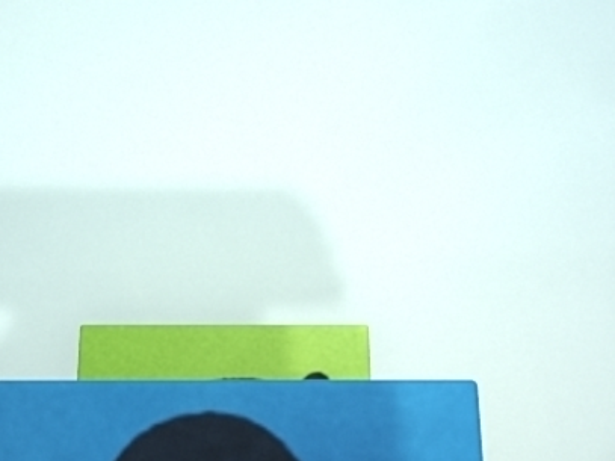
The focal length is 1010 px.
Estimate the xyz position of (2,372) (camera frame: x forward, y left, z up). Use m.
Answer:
(0.220, 0.067, -0.031)

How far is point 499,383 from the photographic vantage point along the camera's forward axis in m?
0.226

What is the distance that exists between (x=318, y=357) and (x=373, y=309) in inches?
2.27

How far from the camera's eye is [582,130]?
24.9 centimetres

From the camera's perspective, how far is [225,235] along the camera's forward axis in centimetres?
23.4

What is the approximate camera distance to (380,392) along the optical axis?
91 mm

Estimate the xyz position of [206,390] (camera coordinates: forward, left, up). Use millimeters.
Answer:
(91, 9, -14)

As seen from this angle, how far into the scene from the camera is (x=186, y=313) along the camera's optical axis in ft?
0.745

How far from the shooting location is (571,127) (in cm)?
24.9

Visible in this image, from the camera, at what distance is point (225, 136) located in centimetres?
24.3

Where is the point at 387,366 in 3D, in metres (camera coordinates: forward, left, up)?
(0.226, -0.018, -0.030)

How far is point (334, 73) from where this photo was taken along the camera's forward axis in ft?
0.822

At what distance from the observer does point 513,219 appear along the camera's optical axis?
0.240m
